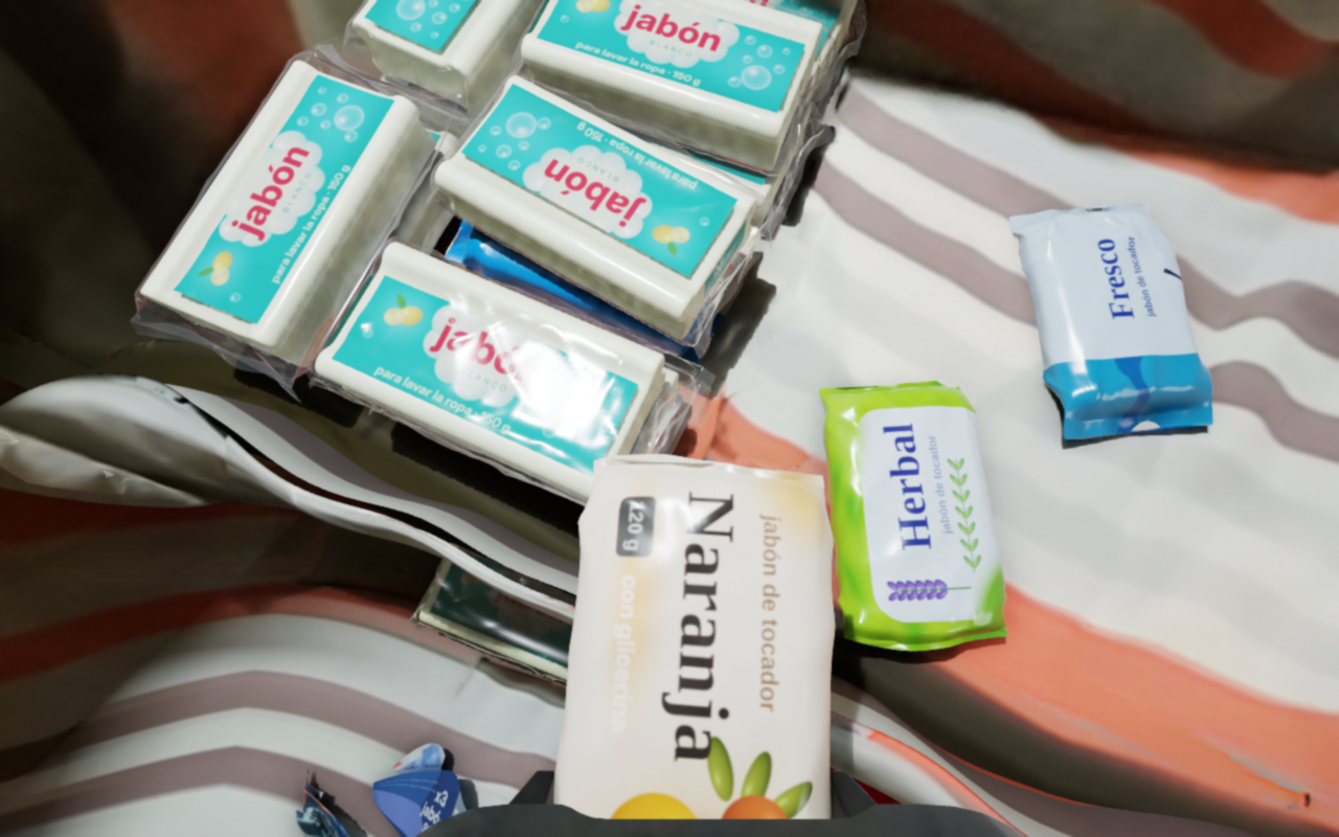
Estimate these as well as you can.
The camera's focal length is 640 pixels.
(1) I'd like to know the width of the green soap bar near (906,581). (in centimetres)
Solution: 5.9
(2) Length of the wrapped soap bar near (1116,289) (longest side)? (in centimetres)
Solution: 9.6
(3) From where this photo was taken, how far away is the green soap bar near (906,581)? (in centimetres)
Solution: 22.9
